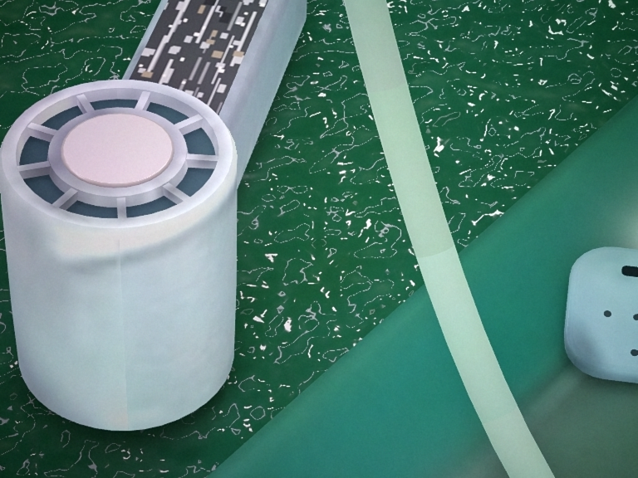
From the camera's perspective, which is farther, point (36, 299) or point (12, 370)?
point (12, 370)

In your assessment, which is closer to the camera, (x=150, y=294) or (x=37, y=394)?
(x=150, y=294)

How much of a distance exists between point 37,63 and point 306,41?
0.073 meters

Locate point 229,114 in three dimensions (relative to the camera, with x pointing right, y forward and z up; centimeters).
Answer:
(-2.1, 48.2, 2.9)

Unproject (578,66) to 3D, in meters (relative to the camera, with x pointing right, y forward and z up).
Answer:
(0.070, 0.550, 0.047)

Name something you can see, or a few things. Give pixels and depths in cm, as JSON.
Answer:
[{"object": "fan", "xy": [80, 181], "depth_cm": 43.3}, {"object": "pale hose", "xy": [420, 221], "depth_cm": 40.1}]

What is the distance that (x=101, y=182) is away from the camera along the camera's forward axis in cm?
43.2

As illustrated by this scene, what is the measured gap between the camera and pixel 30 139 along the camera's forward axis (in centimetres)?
44.7

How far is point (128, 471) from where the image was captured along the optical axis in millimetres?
473

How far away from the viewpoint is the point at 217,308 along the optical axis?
1.490ft

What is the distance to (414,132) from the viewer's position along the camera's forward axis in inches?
15.68

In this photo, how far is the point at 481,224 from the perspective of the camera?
517mm

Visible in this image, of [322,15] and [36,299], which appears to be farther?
[322,15]

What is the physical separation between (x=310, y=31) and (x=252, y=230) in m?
0.070

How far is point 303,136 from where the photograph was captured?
0.535m

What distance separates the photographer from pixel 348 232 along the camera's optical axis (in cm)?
51.5

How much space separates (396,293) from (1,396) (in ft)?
0.328

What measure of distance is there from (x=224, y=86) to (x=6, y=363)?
8.5cm
